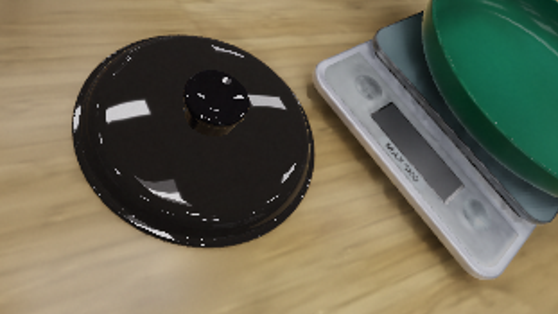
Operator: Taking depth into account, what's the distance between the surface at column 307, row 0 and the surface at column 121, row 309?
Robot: I get 23.3 cm.
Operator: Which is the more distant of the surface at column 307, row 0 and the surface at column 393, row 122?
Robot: That would be the surface at column 307, row 0.
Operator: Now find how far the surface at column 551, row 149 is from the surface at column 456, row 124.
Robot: approx 7.1 cm
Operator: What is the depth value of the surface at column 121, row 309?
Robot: Looks like 13.6 cm.
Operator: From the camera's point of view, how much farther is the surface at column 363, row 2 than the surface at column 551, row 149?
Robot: The surface at column 363, row 2 is 5.0 cm farther back.
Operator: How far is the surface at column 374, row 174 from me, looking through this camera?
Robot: Estimated at 21.9 cm.
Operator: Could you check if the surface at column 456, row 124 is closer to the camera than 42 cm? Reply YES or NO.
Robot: YES
